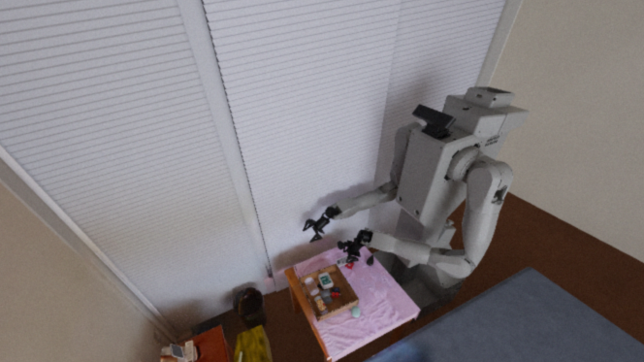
How wide must the gripper open to fit around the brown cardboard box at (x=334, y=271)? Report lengths in metres.
roughly 0.26 m
